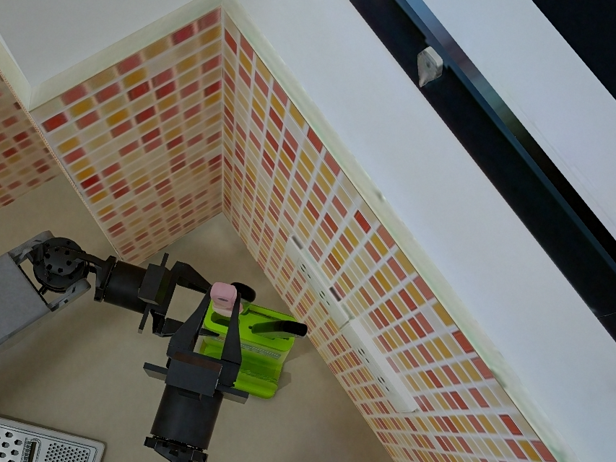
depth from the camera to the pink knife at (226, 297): approx. 0.654 meters
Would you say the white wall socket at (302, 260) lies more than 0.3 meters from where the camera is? yes
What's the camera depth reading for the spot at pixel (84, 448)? approx. 0.999 meters
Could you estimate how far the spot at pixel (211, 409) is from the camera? approx. 0.642 meters
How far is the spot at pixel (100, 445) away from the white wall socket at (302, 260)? approx. 0.461 meters
